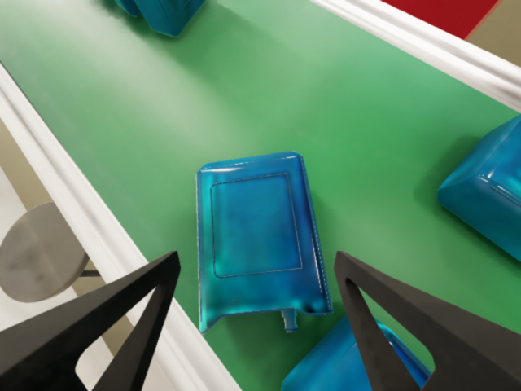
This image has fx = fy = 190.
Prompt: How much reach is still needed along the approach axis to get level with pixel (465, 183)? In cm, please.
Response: 4.6

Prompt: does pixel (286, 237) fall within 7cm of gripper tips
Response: Yes

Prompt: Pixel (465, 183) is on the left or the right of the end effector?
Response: right

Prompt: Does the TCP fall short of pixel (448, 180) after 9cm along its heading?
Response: No

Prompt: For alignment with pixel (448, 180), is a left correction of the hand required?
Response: No

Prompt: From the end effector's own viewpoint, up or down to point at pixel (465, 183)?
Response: up

